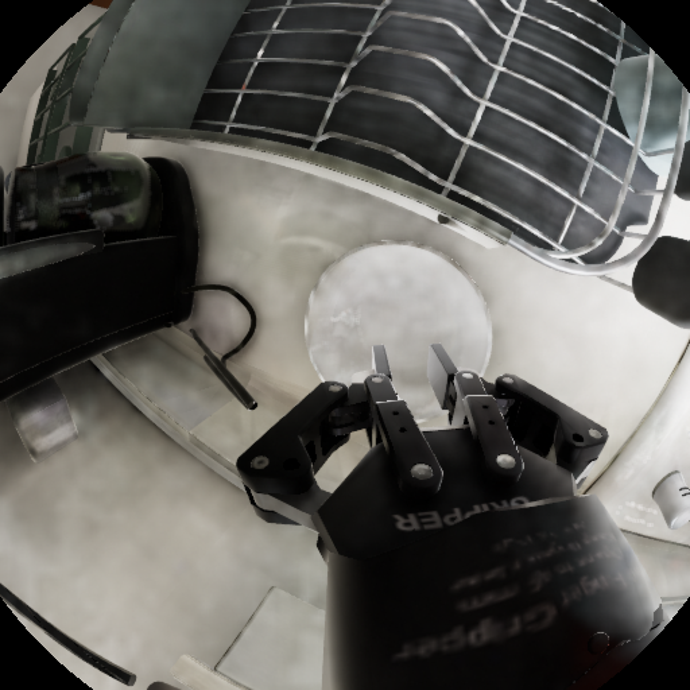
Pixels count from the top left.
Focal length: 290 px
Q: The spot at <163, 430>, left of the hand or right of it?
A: left
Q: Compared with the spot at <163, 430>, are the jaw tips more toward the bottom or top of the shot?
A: top
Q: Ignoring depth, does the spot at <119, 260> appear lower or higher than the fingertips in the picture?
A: higher
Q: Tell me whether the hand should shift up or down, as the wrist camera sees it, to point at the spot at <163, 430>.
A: down
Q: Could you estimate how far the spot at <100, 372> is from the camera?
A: about 268 mm
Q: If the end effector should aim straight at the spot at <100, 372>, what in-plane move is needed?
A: left 332 mm, then down 61 mm
